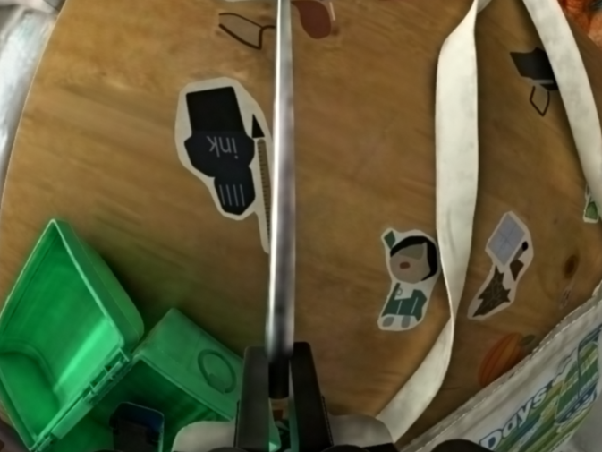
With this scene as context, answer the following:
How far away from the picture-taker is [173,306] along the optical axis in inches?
6.65

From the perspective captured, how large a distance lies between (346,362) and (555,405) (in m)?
0.266

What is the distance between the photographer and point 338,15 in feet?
0.486

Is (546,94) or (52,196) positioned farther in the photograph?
(546,94)

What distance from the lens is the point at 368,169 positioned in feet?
0.545

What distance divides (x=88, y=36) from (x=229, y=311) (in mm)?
175

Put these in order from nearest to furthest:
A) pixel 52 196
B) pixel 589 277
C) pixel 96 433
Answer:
pixel 52 196
pixel 96 433
pixel 589 277

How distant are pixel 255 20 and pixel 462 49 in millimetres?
111

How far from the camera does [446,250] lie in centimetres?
17.4

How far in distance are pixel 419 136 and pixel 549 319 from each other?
19.1 cm

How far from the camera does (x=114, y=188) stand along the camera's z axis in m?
0.152

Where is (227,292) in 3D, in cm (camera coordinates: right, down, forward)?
(-3.8, 3.6, 17.0)

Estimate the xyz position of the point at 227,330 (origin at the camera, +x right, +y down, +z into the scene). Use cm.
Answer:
(-4.0, 5.9, 17.5)

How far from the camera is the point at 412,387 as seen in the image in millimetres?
191

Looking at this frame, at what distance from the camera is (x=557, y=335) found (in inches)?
7.81

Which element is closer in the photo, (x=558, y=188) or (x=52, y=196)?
(x=52, y=196)

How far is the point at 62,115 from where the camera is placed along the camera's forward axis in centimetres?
14.0
